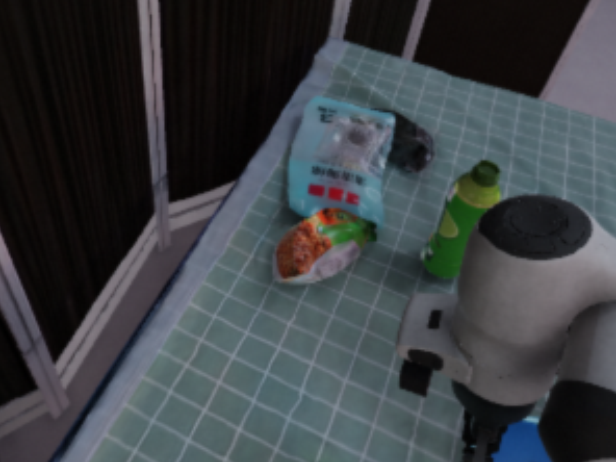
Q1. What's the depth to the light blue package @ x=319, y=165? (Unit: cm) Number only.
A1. 97.4

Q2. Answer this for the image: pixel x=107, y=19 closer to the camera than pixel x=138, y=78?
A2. Yes.

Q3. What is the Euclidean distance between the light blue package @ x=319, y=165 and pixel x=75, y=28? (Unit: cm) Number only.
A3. 46.7

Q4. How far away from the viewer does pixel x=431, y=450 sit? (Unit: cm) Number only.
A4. 74.0

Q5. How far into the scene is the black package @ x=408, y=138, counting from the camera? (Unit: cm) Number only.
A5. 104.5

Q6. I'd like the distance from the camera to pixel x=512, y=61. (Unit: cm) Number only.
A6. 188.3

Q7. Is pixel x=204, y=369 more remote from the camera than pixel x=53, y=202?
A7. No.

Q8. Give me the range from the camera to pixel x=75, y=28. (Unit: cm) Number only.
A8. 86.2

